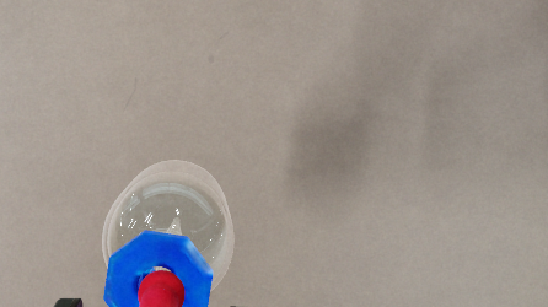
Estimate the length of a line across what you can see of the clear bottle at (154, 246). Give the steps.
Real span ≈ 5.4 cm
Opposite edges: (102, 242), (231, 253)
Span in pixels = √((231 - 102)² + (253 - 242)²) = 129 px
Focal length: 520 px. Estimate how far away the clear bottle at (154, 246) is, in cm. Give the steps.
Distance from the camera = focal length · real span / span in pixels = 520 · 5.4 / 129 = 21.8 cm
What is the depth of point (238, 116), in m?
0.275
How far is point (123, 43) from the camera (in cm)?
27.3
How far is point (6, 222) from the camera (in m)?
0.281
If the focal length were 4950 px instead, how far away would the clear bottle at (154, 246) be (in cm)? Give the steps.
Distance from the camera = focal length · real span / span in pixels = 4950 · 5.4 / 129 = 207.2 cm
